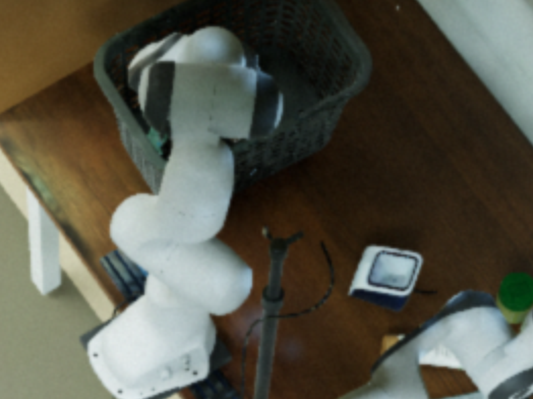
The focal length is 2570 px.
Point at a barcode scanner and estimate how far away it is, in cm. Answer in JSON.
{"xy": [395, 267], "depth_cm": 454.0}
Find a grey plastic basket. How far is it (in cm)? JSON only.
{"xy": [316, 119], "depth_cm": 448.9}
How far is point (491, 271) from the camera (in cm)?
460.8
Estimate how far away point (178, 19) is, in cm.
449.0
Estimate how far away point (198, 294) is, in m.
4.11
